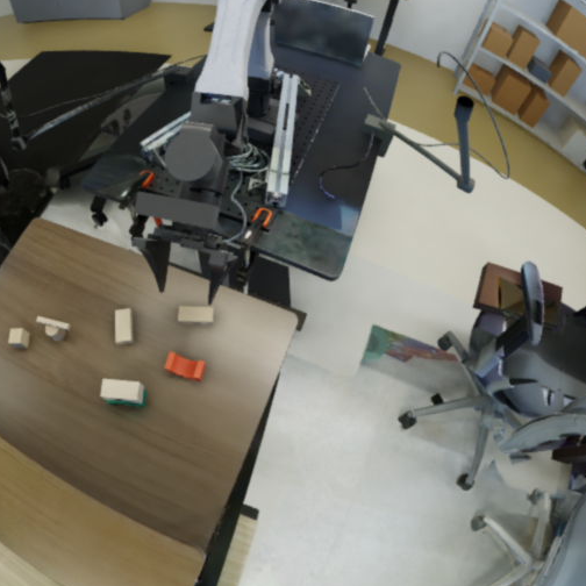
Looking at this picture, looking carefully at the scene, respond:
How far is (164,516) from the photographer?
448 millimetres

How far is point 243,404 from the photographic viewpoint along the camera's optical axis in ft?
1.801

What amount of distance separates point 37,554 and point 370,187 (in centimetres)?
186.8

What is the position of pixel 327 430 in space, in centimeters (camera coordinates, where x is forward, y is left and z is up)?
(121.4, -13.3, -49.7)

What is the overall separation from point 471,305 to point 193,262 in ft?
4.215

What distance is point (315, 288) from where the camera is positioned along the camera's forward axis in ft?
4.764

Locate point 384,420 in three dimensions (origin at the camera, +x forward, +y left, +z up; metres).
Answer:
(1.261, -0.357, -0.477)

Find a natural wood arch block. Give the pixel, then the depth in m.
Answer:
(120, 387), 0.469 m

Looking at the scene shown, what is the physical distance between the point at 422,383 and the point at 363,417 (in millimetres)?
299

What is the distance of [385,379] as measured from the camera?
1331 millimetres

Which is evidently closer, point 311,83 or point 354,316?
point 311,83

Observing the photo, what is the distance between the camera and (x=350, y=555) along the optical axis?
3.356 ft

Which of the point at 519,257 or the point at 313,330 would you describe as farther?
the point at 519,257

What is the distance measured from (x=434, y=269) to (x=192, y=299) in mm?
1310

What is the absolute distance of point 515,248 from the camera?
177.5cm

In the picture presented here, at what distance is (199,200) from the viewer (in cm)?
42.0

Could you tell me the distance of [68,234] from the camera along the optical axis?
2.062 feet

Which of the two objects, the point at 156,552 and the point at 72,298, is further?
the point at 72,298
